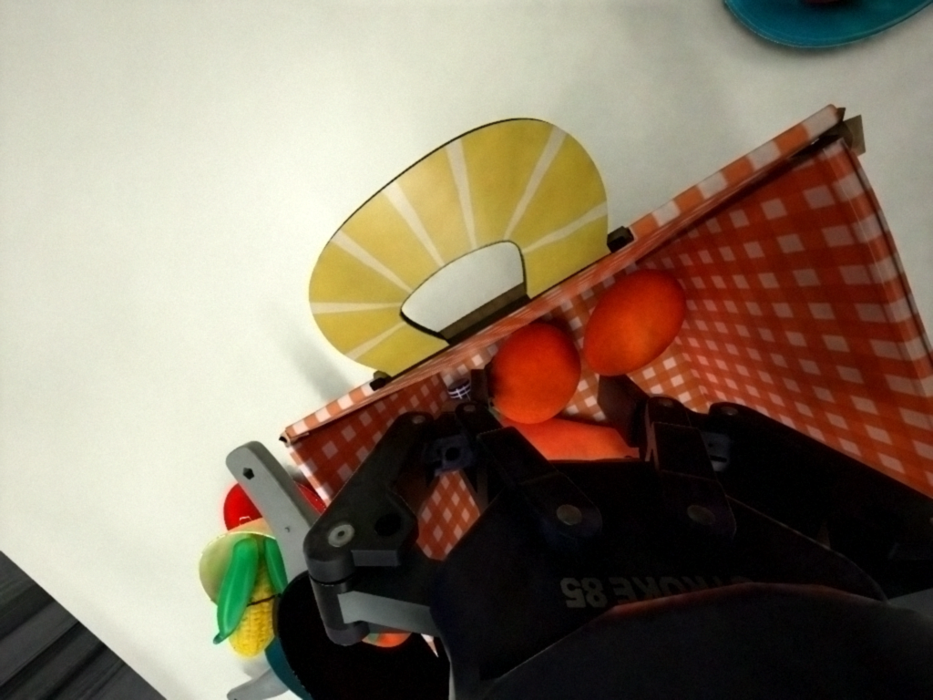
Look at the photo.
Input: Distance the end effector must still advance to draw even with the surface at (222, 644)? (in inches)
Output: 2.3 in
Input: What's the left-right, up-down, front-back correction to get the jaws on the surface at (181, 444)? (in inches)
Output: left 10.5 in, down 3.5 in, forward 2.6 in
Input: Would lining up on the surface at (103, 346) mean heading right?
Output: no
Input: Find the gripper displacement, left-right and up-down in the camera view, that aligns it with the surface at (222, 644). (in inches)
Output: left 11.2 in, down 12.6 in
